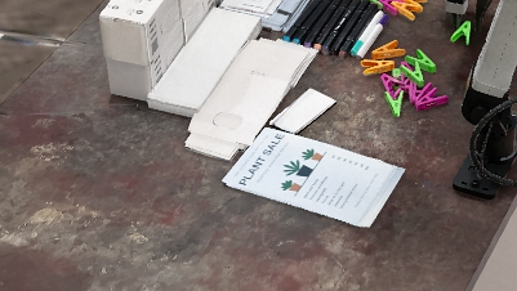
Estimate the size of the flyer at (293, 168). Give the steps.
Real size ≈ 22.4 cm
Endpoints: (243, 153), (374, 194)
Size in pixels = √((374 - 243)² + (194 - 153)²) = 137 px
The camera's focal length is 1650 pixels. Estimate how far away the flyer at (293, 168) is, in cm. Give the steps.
Depth = focal length · real size / size in pixels = 1650 · 22.4 / 137 = 269.8 cm
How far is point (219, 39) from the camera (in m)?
2.801
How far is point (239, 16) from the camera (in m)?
2.854
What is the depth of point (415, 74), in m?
2.713
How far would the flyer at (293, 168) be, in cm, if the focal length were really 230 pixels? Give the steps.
Depth = focal length · real size / size in pixels = 230 · 22.4 / 137 = 37.6 cm
